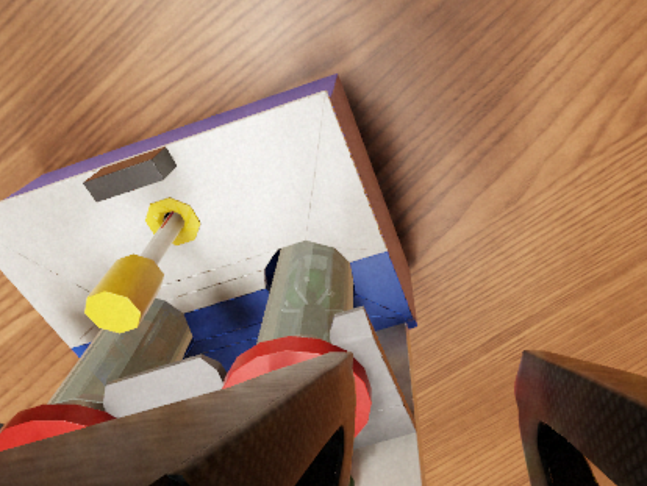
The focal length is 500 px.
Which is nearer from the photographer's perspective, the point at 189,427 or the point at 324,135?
the point at 189,427

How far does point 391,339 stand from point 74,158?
0.644 feet

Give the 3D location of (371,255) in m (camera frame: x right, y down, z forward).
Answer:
(0.024, 0.006, 0.238)

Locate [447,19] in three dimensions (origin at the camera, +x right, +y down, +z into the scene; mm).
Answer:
(63, -110, 246)

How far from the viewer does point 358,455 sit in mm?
195

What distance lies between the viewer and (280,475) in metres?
0.047

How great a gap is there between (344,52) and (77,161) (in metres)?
0.156

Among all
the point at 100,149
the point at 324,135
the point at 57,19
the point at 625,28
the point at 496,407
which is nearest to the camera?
the point at 324,135

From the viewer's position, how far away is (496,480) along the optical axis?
40.9cm

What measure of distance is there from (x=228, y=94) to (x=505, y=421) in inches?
12.11

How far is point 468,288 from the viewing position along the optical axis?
31.8 centimetres

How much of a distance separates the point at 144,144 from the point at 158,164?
69 millimetres

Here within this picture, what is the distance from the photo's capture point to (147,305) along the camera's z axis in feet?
0.628

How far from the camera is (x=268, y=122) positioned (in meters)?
0.213

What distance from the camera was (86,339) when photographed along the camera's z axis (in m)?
0.275

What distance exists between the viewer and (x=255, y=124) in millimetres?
214

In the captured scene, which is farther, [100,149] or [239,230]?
[100,149]
